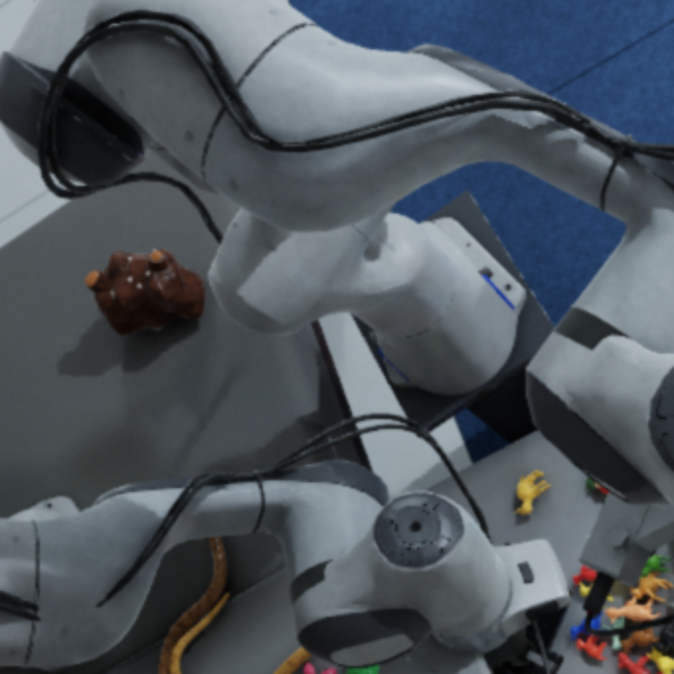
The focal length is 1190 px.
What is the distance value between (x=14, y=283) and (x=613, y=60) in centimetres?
98.1

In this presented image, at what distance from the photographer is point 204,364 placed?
5.096 feet

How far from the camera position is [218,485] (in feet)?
3.296

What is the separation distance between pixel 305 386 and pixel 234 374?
99 millimetres

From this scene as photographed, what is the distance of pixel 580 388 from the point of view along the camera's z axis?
63.3 centimetres

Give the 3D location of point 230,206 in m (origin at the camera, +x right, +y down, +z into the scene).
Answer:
(-0.137, -0.168, 1.628)

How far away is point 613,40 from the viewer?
1948 millimetres

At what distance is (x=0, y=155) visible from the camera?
8.307ft

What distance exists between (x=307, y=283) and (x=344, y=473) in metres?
0.171

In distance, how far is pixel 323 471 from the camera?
40.67 inches

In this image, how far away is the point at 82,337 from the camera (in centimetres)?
166.7

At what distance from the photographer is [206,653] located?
139.7 cm

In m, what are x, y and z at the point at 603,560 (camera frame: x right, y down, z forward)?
(0.169, 0.142, 0.740)

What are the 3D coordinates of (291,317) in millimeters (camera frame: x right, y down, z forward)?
(-39, -16, 1084)

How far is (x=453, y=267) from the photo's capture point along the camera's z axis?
4.132 feet

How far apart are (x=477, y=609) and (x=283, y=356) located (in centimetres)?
59.2
